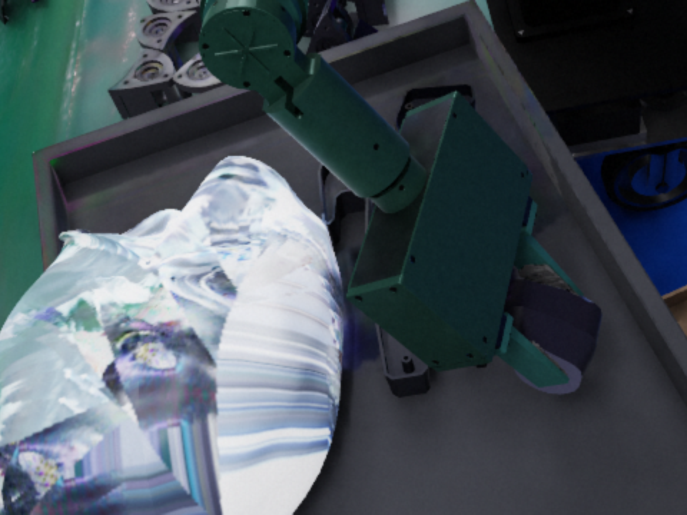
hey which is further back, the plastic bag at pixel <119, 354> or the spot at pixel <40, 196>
The spot at pixel <40, 196> is farther.
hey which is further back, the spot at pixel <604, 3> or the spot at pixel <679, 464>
The spot at pixel <604, 3> is farther.
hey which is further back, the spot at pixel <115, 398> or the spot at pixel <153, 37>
The spot at pixel <153, 37> is farther.
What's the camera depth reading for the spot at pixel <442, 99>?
Approximately 61.0cm.
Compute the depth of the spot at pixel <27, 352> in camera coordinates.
Roughly 63.9cm.
